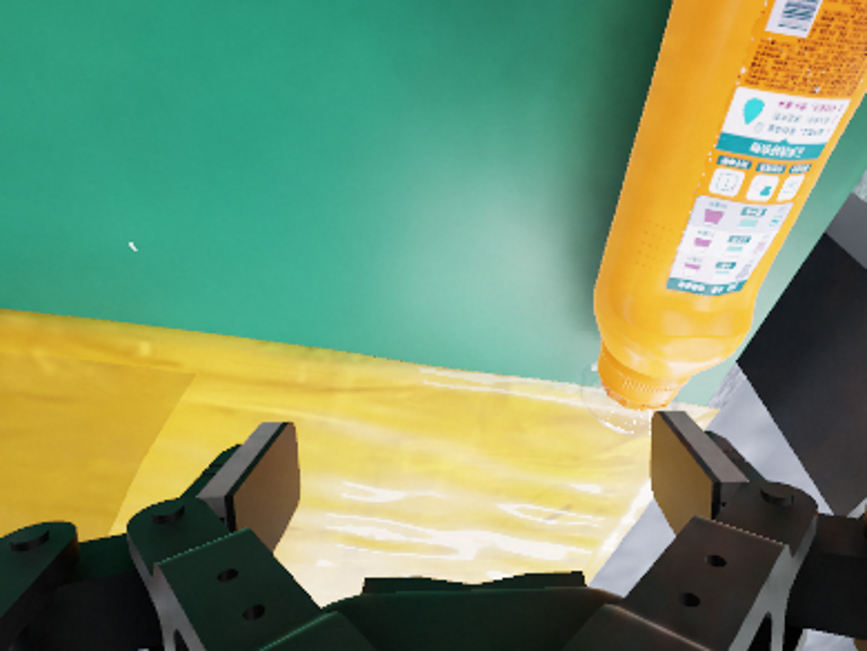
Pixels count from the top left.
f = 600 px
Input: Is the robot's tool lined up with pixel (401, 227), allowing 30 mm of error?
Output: Nope
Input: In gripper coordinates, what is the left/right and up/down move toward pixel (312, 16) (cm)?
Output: Left 7.3 cm / up 13.7 cm
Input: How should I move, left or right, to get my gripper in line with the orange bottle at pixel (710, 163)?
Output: Right
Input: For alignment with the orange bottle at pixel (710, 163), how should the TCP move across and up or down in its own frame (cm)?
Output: Right 10.0 cm / up 7.2 cm
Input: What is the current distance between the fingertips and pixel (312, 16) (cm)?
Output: Approximately 21.4 cm
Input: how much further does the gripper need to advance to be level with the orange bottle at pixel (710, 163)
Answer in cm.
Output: Approximately 11.8 cm
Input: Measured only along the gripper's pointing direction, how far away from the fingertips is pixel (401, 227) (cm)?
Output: Approximately 19.5 cm
